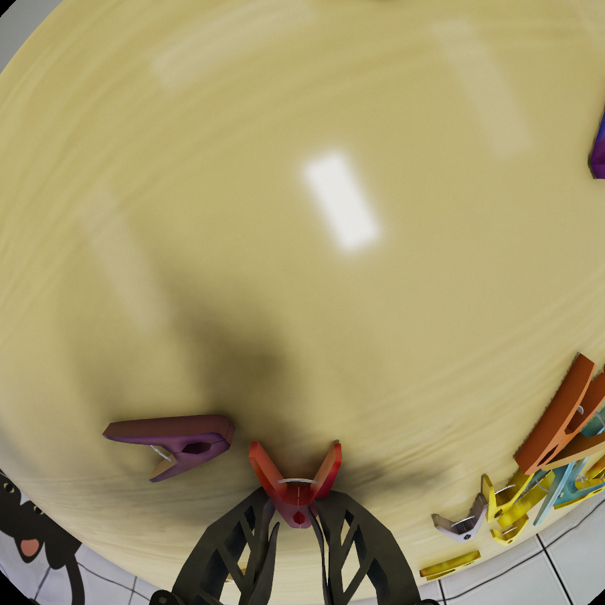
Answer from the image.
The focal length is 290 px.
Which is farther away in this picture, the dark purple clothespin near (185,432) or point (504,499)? point (504,499)
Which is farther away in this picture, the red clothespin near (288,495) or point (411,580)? red clothespin near (288,495)
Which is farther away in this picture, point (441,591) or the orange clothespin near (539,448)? point (441,591)
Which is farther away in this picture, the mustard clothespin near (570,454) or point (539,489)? point (539,489)
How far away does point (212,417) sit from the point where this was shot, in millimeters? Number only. 85
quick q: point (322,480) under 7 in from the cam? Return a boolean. true
